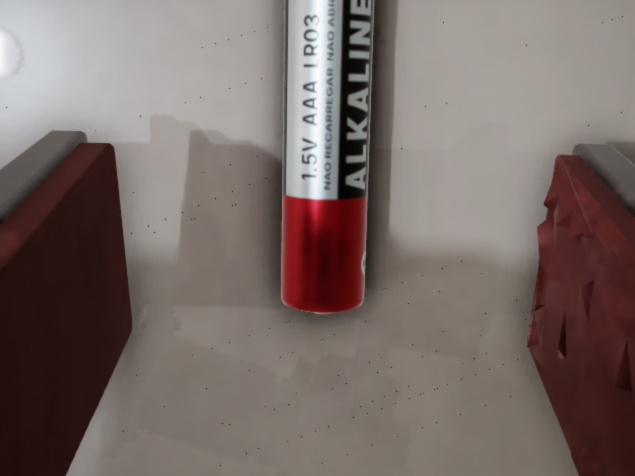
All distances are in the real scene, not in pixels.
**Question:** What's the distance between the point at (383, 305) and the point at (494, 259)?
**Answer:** 0.015 m

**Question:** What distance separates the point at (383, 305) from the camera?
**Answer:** 0.099 m

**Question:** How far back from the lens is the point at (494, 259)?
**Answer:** 0.097 m

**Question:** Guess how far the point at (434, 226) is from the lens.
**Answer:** 0.097 m

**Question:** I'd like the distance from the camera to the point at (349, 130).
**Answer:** 0.085 m

